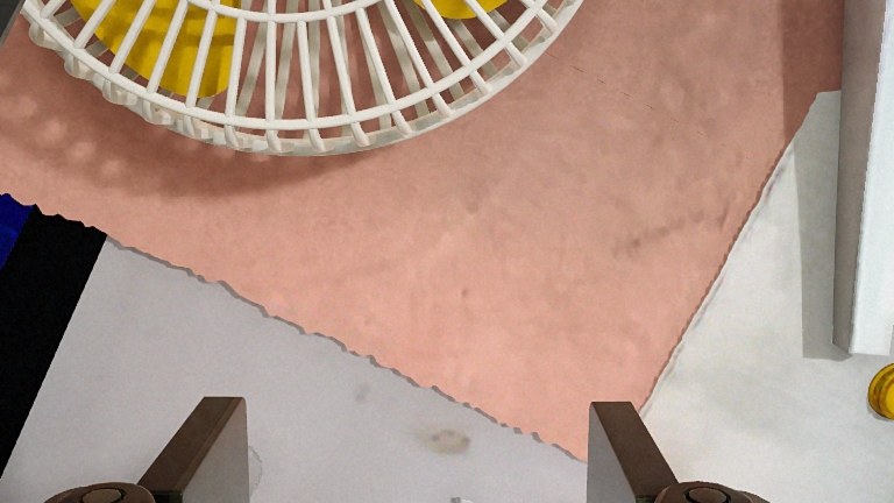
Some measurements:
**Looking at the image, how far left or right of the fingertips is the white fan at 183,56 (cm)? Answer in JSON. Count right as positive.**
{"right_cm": -5.5}

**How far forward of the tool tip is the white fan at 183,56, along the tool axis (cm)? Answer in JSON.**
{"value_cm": 6.6}

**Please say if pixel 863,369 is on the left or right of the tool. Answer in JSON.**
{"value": "right"}

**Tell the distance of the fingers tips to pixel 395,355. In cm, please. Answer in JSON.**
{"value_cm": 11.0}

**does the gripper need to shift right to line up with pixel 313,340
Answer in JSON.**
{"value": false}

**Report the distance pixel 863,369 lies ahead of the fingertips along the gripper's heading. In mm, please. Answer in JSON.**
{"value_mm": 114}

